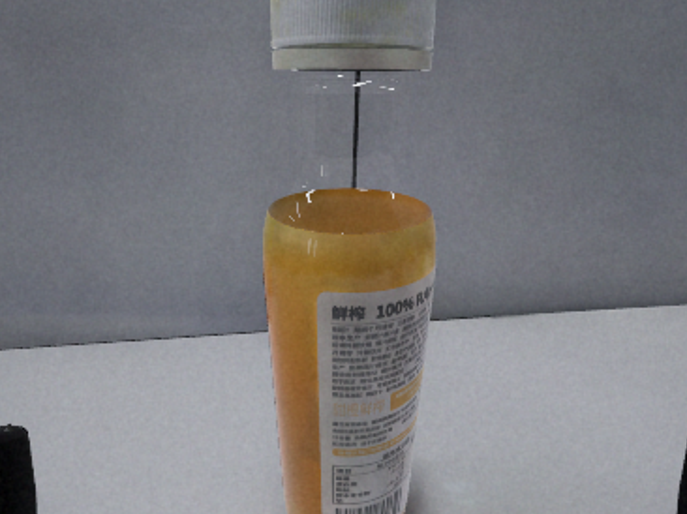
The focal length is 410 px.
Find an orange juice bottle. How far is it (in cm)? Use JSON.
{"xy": [368, 336], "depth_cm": 11.1}
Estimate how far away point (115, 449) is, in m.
0.215
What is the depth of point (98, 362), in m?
0.280
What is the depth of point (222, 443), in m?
0.219
